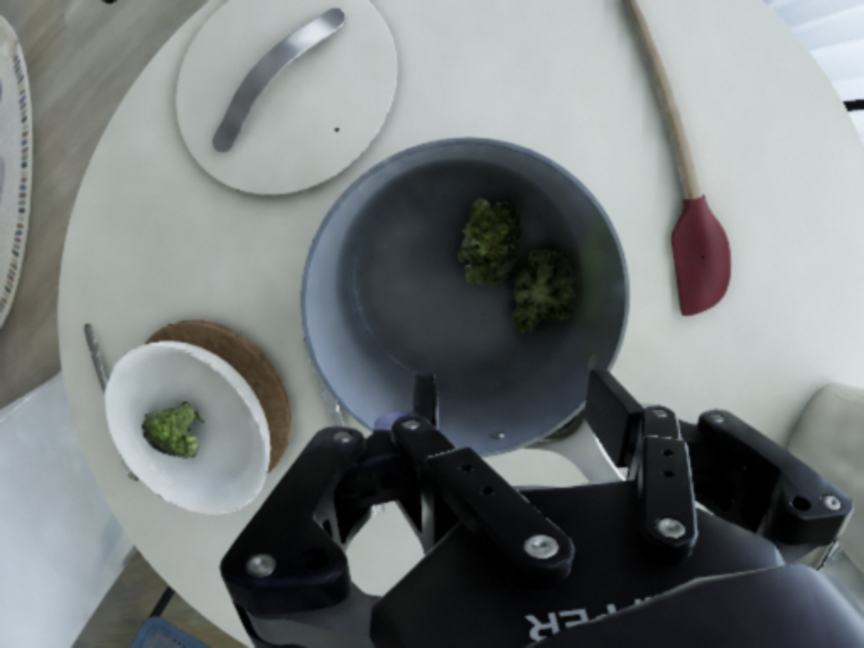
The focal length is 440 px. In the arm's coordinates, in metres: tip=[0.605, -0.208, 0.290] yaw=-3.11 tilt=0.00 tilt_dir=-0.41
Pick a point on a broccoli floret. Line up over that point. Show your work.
Broccoli floret: pixel (500, 226)
Going straight down, the gripper lands at: (469, 287)
Gap right in the picture ≈ 0.017 m
Gap up in the picture ≈ 0.052 m
Picture right, in the arm's axes = (cos(yaw), sin(yaw)) = (cos(-3.11), sin(-3.11)) = (-1.000, -0.032)
Picture up, in the arm's axes = (-sin(yaw), cos(yaw)) = (0.032, -1.000)
Move = gap right × picture right + gap up × picture up = 0.017 × (-1.000, -0.032) + 0.052 × (0.032, -1.000) = (-0.015, -0.053) m
New position = tip + move = (0.605, -0.208) + (-0.015, -0.053) = (0.590, -0.261) m
Length of the move = √((-0.015)² + (-0.053)²) = 0.055 m
Lined up to begin with (within 0.02 m)? 0.055 ≥ 0.02, so no
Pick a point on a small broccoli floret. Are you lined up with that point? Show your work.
Small broccoli floret: pixel (167, 426)
Going straight down, the gripper lands at: (469, 287)
Gap right in the picture ≈ -0.271 m
Gap up in the picture ≈ -0.112 m
Picture right, in the arm's axes = (cos(yaw), sin(yaw)) = (cos(-3.11), sin(-3.11)) = (-1.000, -0.032)
Picture up, in the arm's axes = (-sin(yaw), cos(yaw)) = (0.032, -1.000)
Move = gap right × picture right + gap up × picture up = -0.271 × (-1.000, -0.032) + (-0.112) × (0.032, -1.000) = (0.267, 0.121) m
New position = tip + move = (0.605, -0.208) + (0.267, 0.121) = (0.872, -0.087) m
Length of the move = √(0.267² + 0.121²) = 0.293 m
Lined up (within 0.02 m)? 0.293 ≥ 0.02, so no
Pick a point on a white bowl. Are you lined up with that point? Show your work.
White bowl: pixel (201, 481)
Going straight down, the gripper lands at: (469, 287)
Gap right in the picture ≈ -0.270 m
Gap up in the picture ≈ -0.194 m
Picture right, in the arm's axes = (cos(yaw), sin(yaw)) = (cos(-3.11), sin(-3.11)) = (-1.000, -0.032)
Picture up, in the arm's axes = (-sin(yaw), cos(yaw)) = (0.032, -1.000)
Move = gap right × picture right + gap up × picture up = -0.270 × (-1.000, -0.032) + (-0.194) × (0.032, -1.000) = (0.264, 0.203) m
New position = tip + move = (0.605, -0.208) + (0.264, 0.203) = (0.869, -0.005) m
Length of the move = √(0.264² + 0.203²) = 0.333 m
Lined up (within 0.02 m)? 0.333 ≥ 0.02, so no
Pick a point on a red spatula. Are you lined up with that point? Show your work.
Red spatula: pixel (696, 232)
Going straight down, the gripper lands at: (469, 287)
Gap right in the picture ≈ 0.210 m
Gap up in the picture ≈ 0.054 m
Picture right, in the arm's axes = (cos(yaw), sin(yaw)) = (cos(-3.11), sin(-3.11)) = (-1.000, -0.032)
Picture up, in the arm's axes = (-sin(yaw), cos(yaw)) = (0.032, -1.000)
Move = gap right × picture right + gap up × picture up = 0.210 × (-1.000, -0.032) + 0.054 × (0.032, -1.000) = (-0.208, -0.061) m
New position = tip + move = (0.605, -0.208) + (-0.208, -0.061) = (0.397, -0.269) m
Length of the move = √((-0.208)² + (-0.061)²) = 0.217 m
Lined up (within 0.02 m)? 0.217 ≥ 0.02, so no
